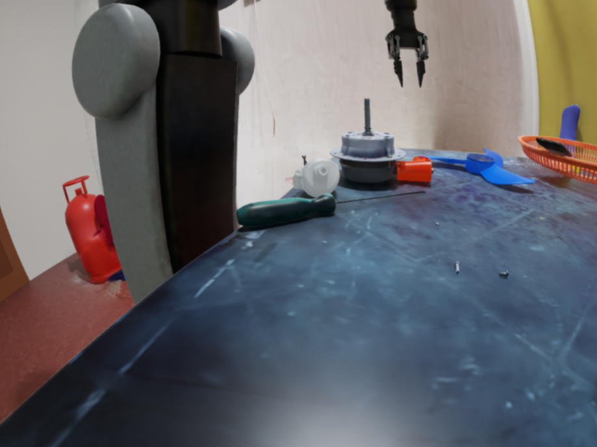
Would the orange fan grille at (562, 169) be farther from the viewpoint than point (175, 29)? yes
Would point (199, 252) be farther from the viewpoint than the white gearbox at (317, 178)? yes
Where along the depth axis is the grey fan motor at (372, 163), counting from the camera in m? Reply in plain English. The grey fan motor at (372, 163) sits about 0.318 m away.
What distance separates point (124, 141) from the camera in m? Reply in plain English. Roughly 0.286 m.
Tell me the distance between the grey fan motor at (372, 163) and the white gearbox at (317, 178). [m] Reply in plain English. Looks like 0.082 m.
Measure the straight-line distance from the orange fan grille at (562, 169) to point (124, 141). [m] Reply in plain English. They're about 0.629 m apart.
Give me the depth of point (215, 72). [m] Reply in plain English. Estimated at 0.335 m.
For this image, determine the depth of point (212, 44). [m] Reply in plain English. It's 0.319 m away.
